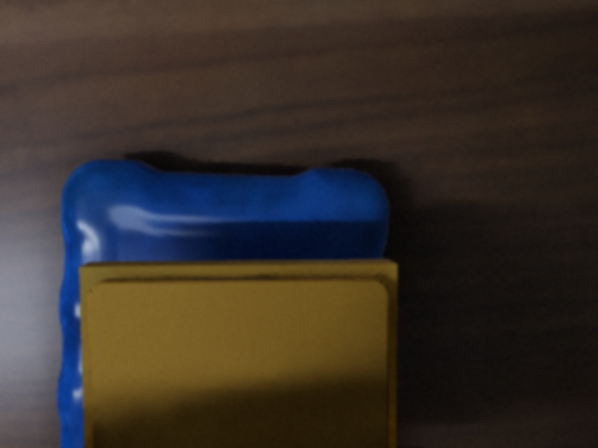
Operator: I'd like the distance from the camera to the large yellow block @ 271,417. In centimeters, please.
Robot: 13.5
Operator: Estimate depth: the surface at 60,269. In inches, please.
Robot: 7.9
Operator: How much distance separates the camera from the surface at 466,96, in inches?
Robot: 8.2
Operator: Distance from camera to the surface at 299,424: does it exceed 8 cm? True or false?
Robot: true
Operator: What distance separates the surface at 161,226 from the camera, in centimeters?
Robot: 17.7
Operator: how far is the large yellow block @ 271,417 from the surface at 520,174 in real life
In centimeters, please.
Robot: 11.7
